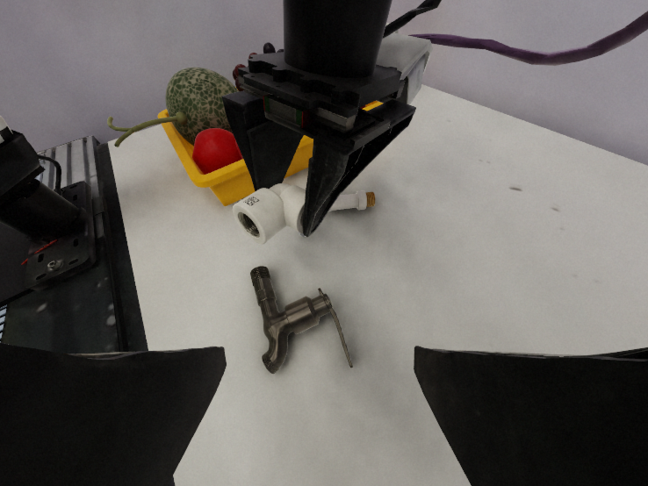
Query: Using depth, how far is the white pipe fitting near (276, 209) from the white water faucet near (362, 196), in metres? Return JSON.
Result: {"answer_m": 0.161}
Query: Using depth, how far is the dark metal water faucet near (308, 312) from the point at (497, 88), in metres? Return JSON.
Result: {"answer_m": 0.571}
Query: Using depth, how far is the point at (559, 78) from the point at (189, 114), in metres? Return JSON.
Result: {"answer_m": 0.600}
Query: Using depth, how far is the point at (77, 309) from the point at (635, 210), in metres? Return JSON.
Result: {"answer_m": 0.704}
